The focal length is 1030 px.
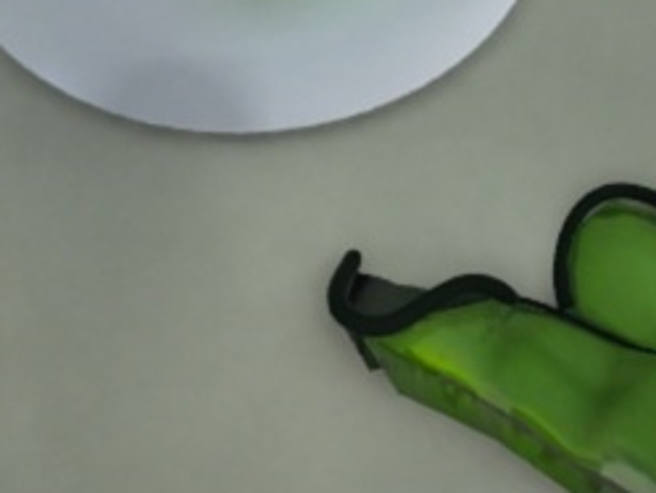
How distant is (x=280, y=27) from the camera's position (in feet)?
1.541

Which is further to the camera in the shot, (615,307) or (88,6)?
(88,6)

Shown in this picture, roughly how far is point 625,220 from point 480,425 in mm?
108

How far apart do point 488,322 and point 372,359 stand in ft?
0.152

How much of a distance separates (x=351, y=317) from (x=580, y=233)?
107mm

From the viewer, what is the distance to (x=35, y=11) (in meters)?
0.475

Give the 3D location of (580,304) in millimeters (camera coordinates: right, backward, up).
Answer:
(100, -398, -23)

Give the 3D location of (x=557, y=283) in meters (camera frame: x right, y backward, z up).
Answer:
(0.091, -0.402, -0.015)

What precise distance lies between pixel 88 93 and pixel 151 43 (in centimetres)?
4.0

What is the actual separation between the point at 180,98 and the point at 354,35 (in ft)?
0.270

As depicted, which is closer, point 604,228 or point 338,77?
point 604,228

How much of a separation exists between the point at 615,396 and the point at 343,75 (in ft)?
0.602

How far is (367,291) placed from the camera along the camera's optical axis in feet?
1.323

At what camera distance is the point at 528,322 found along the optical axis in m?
0.390

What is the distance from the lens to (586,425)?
36.3 cm

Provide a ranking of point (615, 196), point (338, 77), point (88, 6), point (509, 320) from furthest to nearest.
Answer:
point (88, 6), point (338, 77), point (615, 196), point (509, 320)

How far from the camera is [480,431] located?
38.0 cm

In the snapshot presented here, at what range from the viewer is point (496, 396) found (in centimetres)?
36.8

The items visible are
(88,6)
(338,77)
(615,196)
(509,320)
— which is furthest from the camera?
(88,6)

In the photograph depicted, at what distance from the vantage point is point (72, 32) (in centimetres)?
46.9

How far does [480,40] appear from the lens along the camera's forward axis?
1.479 feet

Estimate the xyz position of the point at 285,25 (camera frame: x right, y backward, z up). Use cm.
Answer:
(-1.8, -47.0, 10.0)

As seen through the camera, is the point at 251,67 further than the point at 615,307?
Yes
